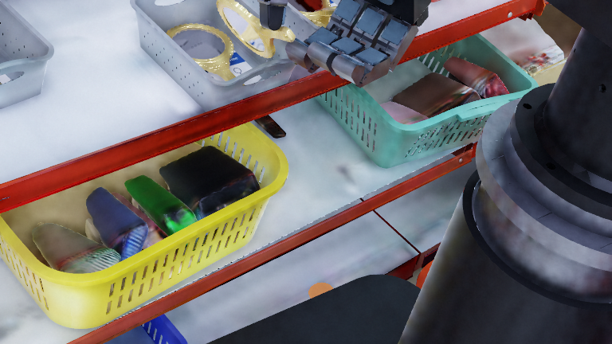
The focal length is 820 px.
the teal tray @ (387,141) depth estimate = 1.3 metres
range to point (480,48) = 1.5 metres
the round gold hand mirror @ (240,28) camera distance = 0.9 metres
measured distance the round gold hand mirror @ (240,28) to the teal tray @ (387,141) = 0.4 metres
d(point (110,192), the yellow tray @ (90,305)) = 0.2 metres
